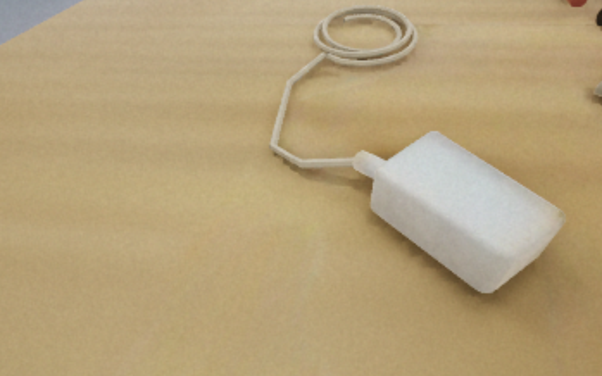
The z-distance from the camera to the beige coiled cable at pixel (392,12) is 28.0 cm.
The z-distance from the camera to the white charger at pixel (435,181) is 12.1 cm.
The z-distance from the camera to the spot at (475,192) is 11.6 cm.
